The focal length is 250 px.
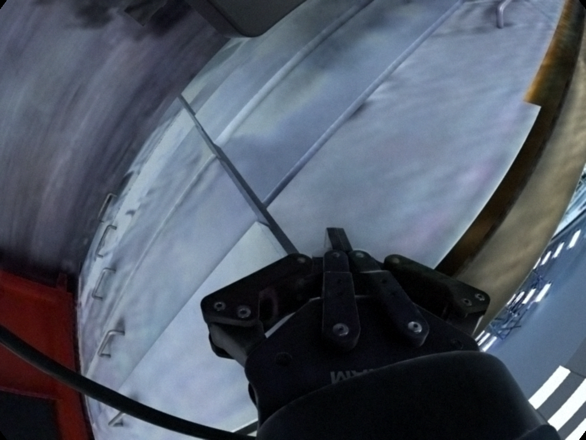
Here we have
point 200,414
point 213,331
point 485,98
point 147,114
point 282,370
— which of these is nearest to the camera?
point 282,370

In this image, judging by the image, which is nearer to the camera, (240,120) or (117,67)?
(240,120)

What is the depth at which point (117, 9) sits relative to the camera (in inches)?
14.93

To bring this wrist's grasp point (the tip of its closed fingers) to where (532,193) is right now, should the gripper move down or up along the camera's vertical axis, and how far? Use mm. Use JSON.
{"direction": "up", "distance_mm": 31}

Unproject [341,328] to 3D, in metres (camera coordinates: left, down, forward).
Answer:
(-0.015, 0.033, 0.071)

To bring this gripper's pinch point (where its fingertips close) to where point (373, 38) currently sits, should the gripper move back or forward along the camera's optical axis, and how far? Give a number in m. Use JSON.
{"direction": "forward", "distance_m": 0.057}

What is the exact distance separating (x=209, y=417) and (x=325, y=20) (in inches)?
19.79

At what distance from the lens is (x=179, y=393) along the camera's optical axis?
0.201 metres

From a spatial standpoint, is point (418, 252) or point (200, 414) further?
point (200, 414)

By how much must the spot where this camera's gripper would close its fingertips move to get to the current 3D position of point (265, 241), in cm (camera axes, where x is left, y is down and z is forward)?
(5.1, 0.4, 3.3)

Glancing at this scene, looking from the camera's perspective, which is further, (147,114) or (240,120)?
(147,114)

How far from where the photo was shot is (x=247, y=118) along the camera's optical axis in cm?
30.1

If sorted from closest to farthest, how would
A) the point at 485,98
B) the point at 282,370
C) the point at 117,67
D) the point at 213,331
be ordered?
the point at 282,370 → the point at 213,331 → the point at 485,98 → the point at 117,67

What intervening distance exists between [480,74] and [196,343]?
0.363 meters

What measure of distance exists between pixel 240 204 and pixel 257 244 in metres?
0.060

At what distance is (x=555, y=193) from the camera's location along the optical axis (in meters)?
0.094

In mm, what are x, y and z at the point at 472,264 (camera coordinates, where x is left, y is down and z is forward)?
(-107, 26, 119)

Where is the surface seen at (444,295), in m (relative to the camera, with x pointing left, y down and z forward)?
(-0.070, 0.035, 0.096)

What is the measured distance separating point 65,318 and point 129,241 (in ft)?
2.010

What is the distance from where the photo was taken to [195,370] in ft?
0.654

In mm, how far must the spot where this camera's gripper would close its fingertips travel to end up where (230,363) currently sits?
134

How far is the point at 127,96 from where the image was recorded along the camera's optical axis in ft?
1.858

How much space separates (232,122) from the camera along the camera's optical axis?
0.299 m

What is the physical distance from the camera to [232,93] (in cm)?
33.3

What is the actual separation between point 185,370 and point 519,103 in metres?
0.388

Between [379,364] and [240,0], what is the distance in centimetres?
13.6

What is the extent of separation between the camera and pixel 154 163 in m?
0.463
